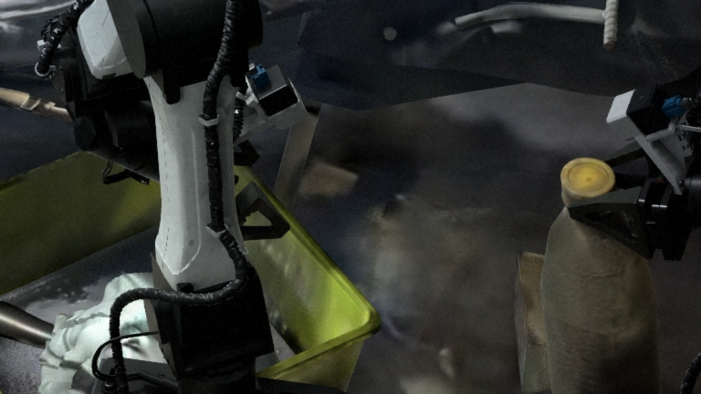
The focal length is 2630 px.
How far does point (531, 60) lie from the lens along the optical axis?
2384 millimetres

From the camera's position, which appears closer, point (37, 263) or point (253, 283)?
point (253, 283)

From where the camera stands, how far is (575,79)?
2393 mm

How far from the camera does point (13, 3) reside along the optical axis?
95.28 inches

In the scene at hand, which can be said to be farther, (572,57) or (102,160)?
(102,160)

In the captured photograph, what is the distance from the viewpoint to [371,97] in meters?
2.567

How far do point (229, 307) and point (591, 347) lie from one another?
0.452 metres

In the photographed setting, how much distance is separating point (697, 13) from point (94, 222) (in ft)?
2.388

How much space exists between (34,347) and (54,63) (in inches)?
24.26

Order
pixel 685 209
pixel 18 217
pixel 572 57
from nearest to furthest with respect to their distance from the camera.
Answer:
pixel 685 209 → pixel 572 57 → pixel 18 217

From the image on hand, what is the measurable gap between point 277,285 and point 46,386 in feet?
0.875

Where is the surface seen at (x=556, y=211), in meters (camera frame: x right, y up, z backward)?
(0.224, -0.015, -2.865)

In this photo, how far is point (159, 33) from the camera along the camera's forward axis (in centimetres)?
186.0

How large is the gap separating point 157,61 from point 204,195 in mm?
138

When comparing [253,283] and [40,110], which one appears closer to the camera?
[253,283]

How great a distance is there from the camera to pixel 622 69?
2.375m

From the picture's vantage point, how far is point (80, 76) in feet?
6.936

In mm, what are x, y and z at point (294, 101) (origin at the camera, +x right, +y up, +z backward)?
(-47, 80, -2207)

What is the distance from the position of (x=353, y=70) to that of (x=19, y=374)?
18.25 inches

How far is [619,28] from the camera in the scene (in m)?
2.338

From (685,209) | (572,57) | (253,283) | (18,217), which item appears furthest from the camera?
(18,217)

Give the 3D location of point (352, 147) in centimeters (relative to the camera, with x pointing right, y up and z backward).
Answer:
(0.3, 5.5, -292.7)

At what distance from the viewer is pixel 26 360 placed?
8.750 feet
